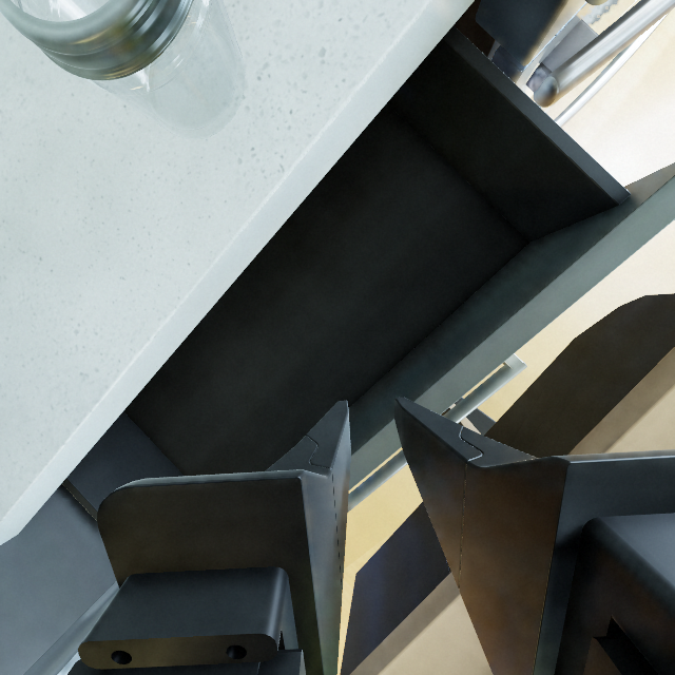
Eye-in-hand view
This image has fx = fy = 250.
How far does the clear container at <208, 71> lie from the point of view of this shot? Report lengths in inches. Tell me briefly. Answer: I'd say 4.9 inches.
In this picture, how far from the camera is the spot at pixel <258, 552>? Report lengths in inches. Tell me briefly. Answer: Depth: 1.4 inches.
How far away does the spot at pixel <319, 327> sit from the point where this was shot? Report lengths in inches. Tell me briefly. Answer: 13.9 inches or so.
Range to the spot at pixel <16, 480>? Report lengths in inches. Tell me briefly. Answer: Maybe 8.5 inches.
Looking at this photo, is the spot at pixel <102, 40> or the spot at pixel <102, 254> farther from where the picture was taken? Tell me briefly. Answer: My answer is the spot at pixel <102, 254>.
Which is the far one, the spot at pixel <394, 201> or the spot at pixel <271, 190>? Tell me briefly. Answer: The spot at pixel <394, 201>, it's more distant.
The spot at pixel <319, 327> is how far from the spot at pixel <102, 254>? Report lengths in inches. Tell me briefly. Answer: approx 9.0 inches
